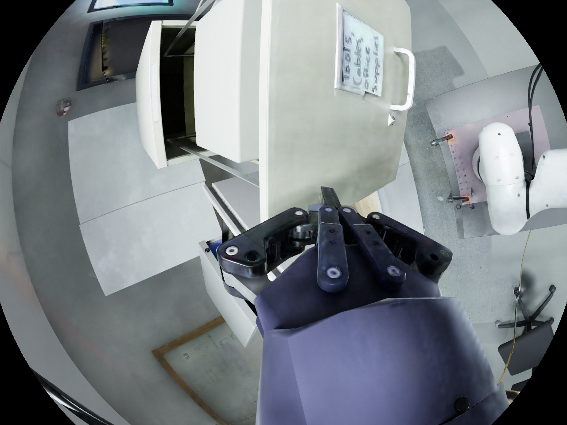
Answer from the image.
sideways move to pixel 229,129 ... 0.124m left
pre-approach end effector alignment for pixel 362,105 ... 0.045m right and 0.080m up
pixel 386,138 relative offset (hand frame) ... 0.108m right, 0.040m up and 0.124m forward
